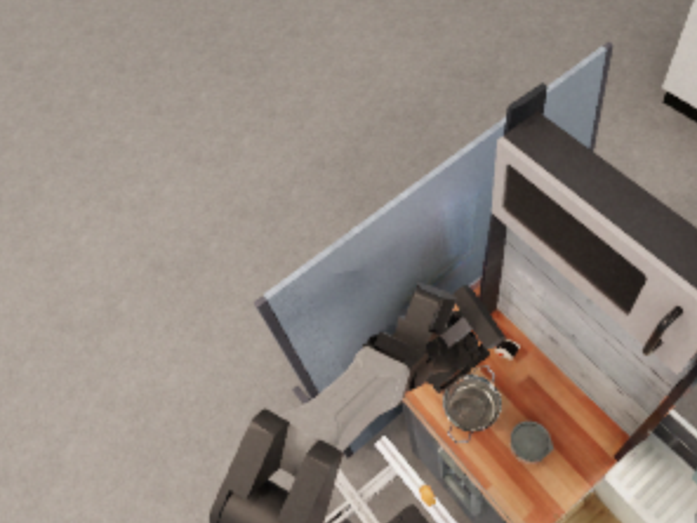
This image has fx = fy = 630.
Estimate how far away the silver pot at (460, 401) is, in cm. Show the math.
Physical span ≈ 9.8 cm
Opposite edges: (449, 420), (496, 387)
Span in pixels = √((496 - 449)² + (420 - 387)²) = 57 px
Depth = focal length × physical span / span in pixels = 630 × 9.8 / 57 = 108.3 cm
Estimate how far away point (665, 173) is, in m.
1.972
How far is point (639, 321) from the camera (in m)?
0.747
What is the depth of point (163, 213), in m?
2.050
